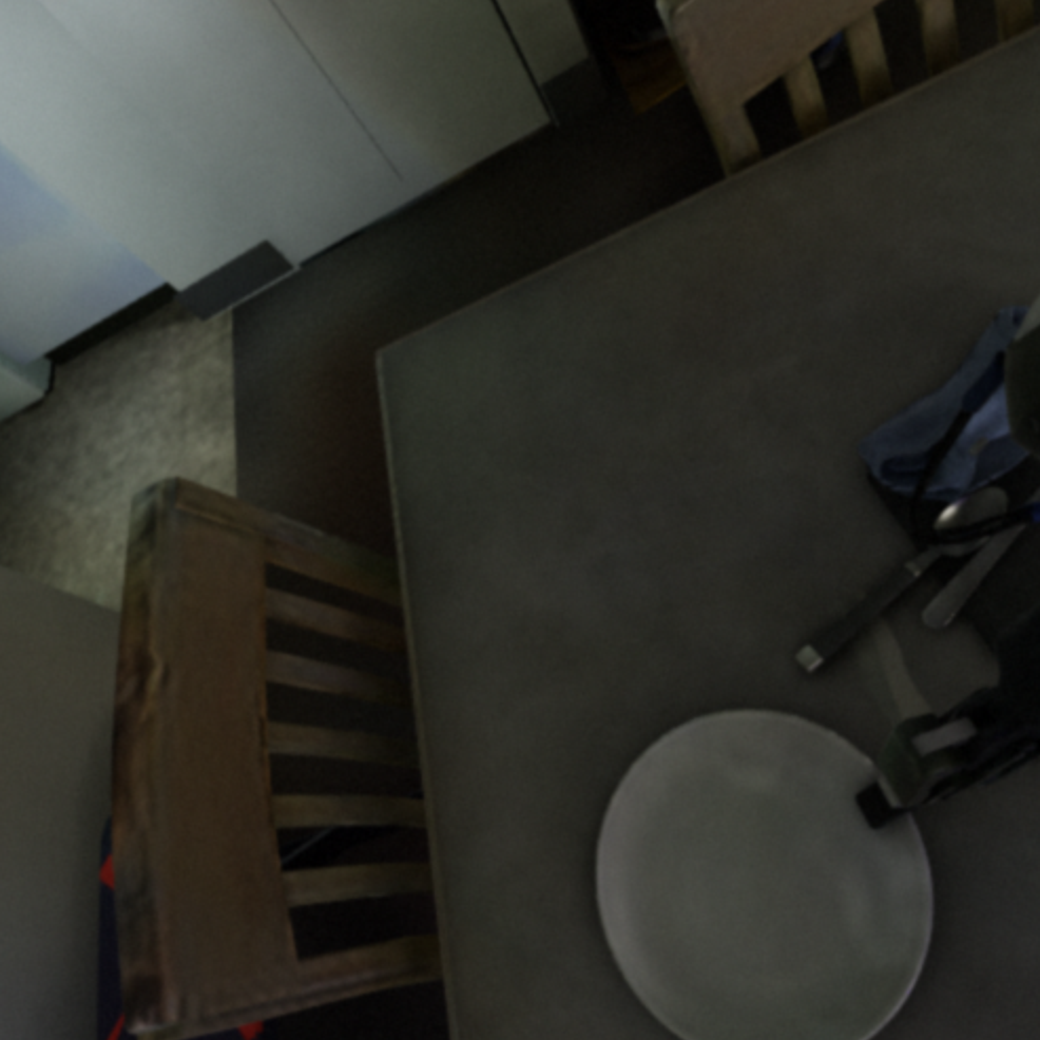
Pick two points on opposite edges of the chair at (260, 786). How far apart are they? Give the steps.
Real size: about 40.8 cm
Endpoints: (229, 496), (285, 1014)
Size in the image = sqrt((285 - 229)^2 + (1014 - 496)^2) = 521 px
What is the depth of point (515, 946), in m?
0.576
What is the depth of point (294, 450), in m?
1.989
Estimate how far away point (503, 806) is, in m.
0.616
